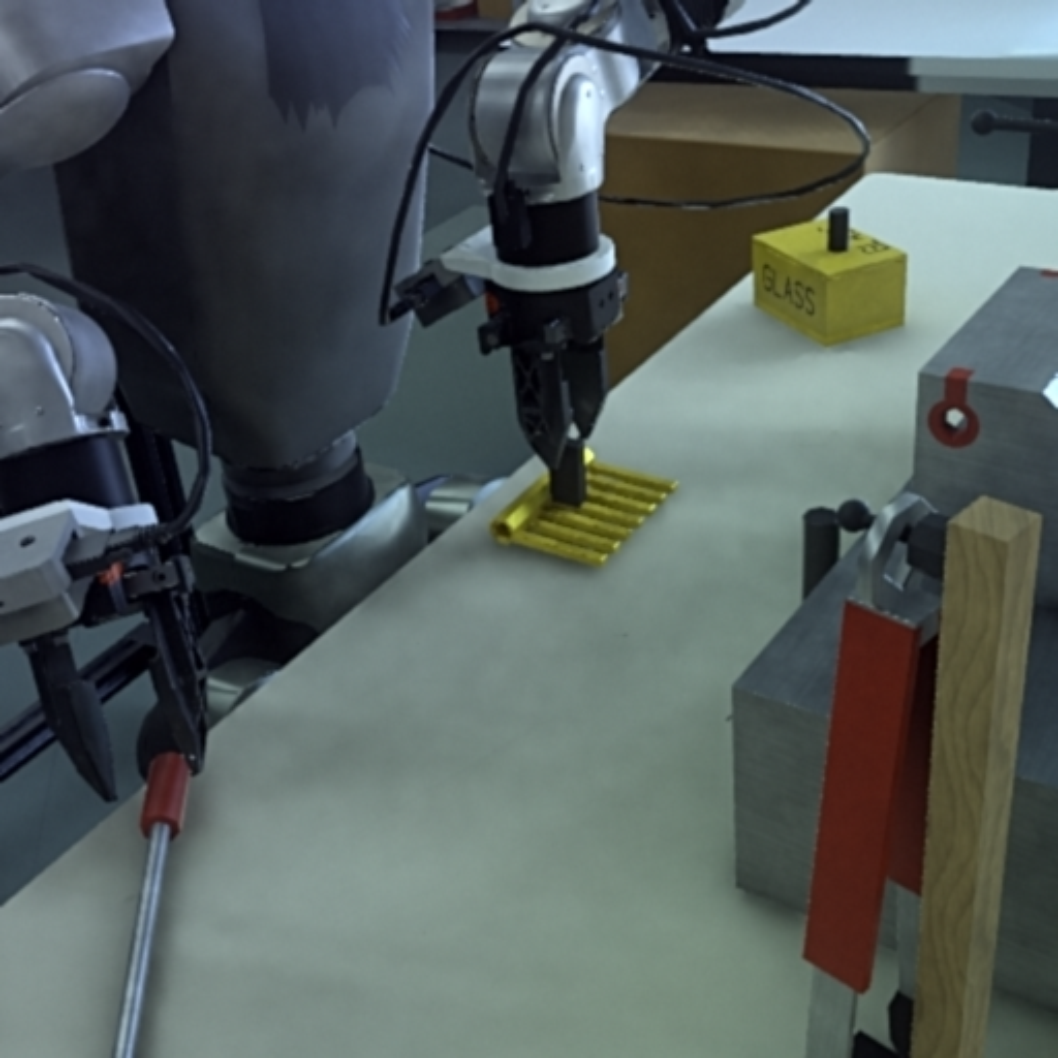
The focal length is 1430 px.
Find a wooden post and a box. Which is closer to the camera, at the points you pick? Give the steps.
Wooden post: pixel (986, 546), depth: about 29.8 cm
Box: pixel (821, 292), depth: about 95.0 cm
Compare the depths: 29.8 < 95.0
Answer: wooden post
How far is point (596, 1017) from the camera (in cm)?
50.3
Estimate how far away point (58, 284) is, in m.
0.564
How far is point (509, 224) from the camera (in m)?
0.686
